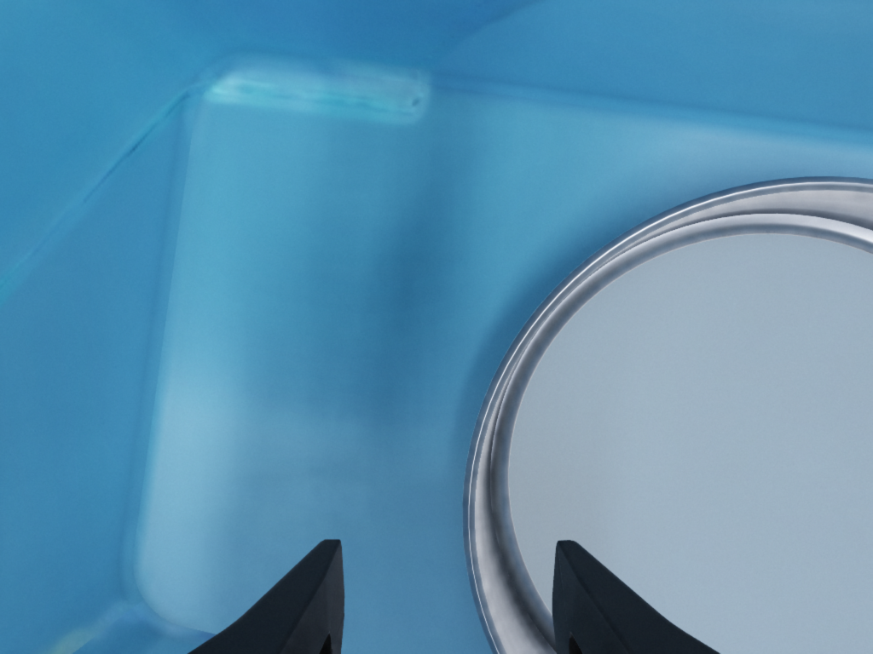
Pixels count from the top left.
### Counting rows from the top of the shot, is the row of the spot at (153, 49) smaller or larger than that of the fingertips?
smaller

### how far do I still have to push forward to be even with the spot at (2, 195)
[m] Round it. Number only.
0.05

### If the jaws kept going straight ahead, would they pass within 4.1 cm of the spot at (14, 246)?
no

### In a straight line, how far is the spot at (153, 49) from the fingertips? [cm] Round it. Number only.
15

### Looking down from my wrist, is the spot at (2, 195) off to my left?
yes

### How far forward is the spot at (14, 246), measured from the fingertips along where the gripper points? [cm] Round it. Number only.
5

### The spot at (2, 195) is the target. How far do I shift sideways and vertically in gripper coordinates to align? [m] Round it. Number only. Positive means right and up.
[-0.09, 0.05]

